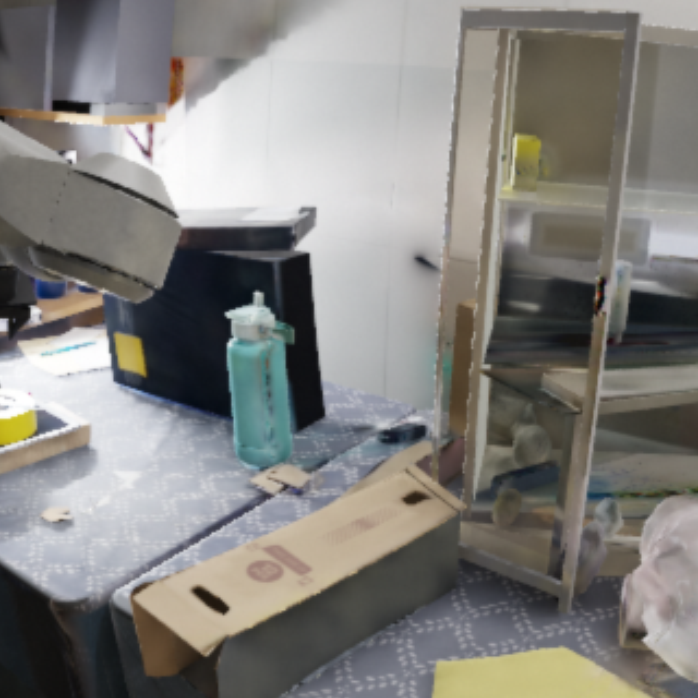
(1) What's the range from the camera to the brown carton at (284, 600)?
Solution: 2.5 ft.
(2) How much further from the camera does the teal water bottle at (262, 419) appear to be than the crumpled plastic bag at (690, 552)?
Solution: By about 1.7 ft.
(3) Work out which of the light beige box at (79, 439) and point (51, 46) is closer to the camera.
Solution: The light beige box at (79, 439), by the look of it.
